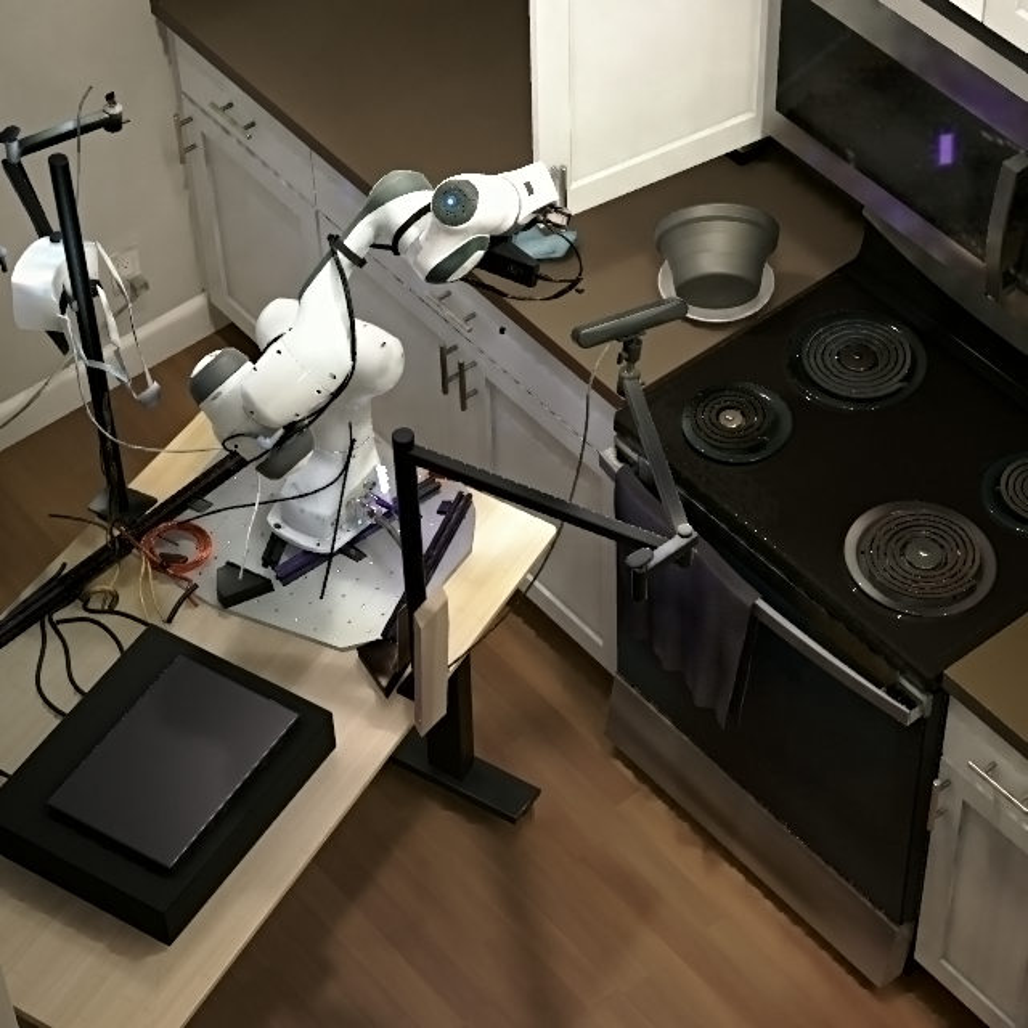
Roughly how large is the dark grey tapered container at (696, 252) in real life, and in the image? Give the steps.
True span ~ 18.6 cm
Edge pixels: (661, 256), (769, 256)
Span in the image = 769 - 661 = 108 px
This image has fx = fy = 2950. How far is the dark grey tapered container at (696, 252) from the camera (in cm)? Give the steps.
Distance = focal length * true span / span in the image = 2950 * 18.6 / 108 = 508.1 cm
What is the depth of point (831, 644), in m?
4.770
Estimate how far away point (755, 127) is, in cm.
472.6
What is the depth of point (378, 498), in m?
4.891
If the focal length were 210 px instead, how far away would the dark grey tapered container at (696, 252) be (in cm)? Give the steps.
Distance = focal length * true span / span in the image = 210 * 18.6 / 108 = 36.2 cm
